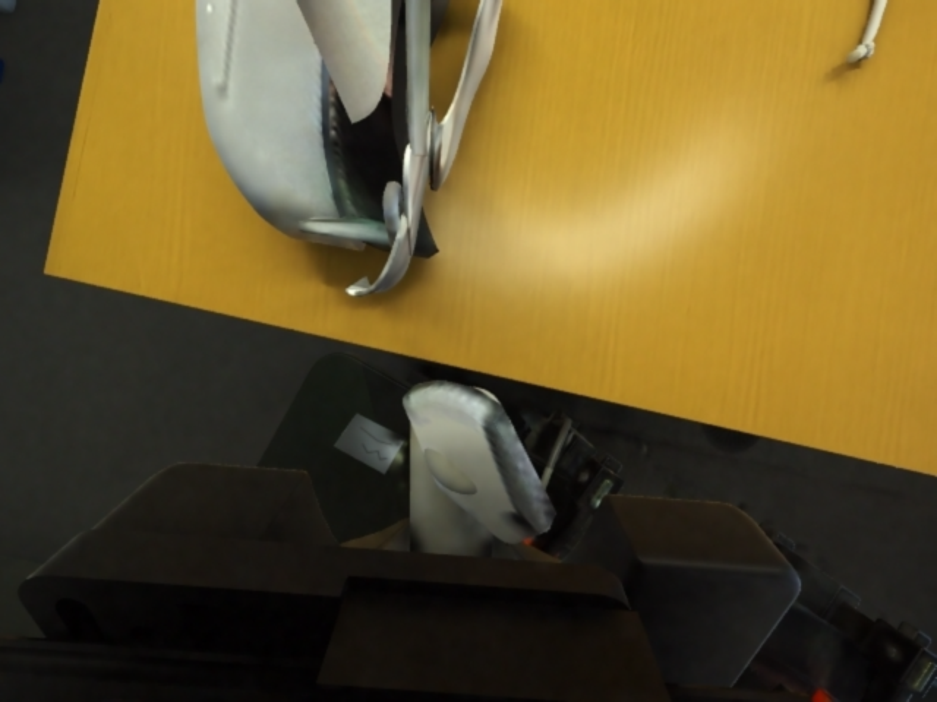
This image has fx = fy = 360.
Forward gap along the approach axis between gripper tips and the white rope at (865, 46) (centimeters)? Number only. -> 20.3
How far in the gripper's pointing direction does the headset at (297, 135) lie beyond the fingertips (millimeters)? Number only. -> 67
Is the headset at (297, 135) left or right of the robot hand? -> left
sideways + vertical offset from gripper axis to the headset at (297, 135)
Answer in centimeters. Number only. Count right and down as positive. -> -6.5, -15.0
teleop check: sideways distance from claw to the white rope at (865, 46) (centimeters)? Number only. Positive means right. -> 26.8
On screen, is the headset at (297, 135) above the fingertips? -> yes
